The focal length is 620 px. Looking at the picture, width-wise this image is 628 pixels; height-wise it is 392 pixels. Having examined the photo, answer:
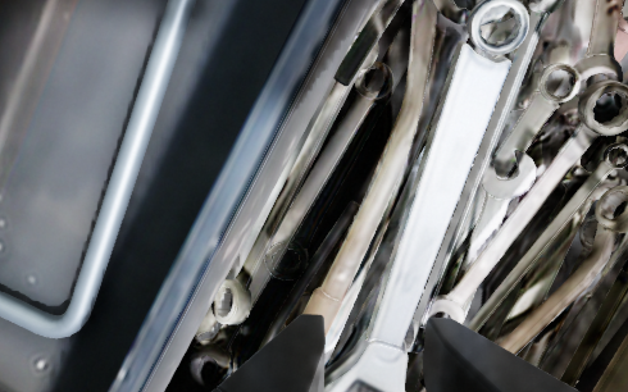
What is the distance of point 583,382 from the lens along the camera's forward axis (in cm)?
32.5

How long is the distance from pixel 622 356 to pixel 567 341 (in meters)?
0.065

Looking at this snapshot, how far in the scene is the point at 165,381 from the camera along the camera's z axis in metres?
0.231

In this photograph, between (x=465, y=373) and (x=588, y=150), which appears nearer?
(x=465, y=373)

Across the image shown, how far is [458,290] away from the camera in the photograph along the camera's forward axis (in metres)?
0.292

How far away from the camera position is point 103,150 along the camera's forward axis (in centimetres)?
22.6

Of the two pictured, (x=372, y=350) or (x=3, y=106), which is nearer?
(x=3, y=106)

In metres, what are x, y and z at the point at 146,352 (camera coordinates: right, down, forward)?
(-0.050, 0.047, 0.187)

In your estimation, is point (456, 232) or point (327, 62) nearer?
point (327, 62)

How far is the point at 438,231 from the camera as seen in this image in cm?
27.2

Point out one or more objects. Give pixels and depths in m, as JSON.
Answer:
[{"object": "silver adjustable wrench", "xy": [450, 153], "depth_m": 0.259}, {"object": "small combination spanner", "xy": [499, 241], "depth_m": 0.282}, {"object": "thin spanner", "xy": [520, 268], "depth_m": 0.288}]

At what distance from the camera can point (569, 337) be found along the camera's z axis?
0.325 metres

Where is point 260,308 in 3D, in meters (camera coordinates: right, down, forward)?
(-0.029, 0.062, 0.345)

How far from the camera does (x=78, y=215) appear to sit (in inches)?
9.19

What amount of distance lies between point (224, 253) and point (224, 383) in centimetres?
12.2

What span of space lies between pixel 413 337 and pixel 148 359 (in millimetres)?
156

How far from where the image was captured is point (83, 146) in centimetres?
22.7

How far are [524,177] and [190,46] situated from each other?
0.156 meters
